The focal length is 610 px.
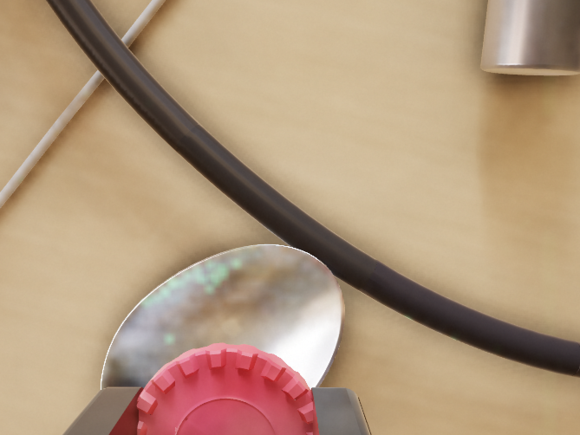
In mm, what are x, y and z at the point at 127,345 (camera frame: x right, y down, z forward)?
(-37, 29, 138)

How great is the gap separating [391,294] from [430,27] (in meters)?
0.059

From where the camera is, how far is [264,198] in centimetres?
12.0

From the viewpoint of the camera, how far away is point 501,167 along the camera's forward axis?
0.452ft

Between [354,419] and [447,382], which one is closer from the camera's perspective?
[354,419]

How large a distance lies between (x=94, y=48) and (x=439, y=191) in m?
0.079

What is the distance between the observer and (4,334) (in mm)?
143

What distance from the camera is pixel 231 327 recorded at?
13.6 cm

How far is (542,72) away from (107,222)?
9.8 centimetres

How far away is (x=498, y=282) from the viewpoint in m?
0.140

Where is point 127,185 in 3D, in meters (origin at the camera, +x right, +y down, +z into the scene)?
(-0.037, -0.007, 0.140)

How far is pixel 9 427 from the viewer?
0.474 ft

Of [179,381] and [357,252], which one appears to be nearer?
[179,381]

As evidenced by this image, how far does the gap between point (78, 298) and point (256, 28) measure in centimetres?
7.4

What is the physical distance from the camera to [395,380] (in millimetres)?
142

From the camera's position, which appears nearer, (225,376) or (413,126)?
(225,376)

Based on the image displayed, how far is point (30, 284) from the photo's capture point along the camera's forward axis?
0.465 feet

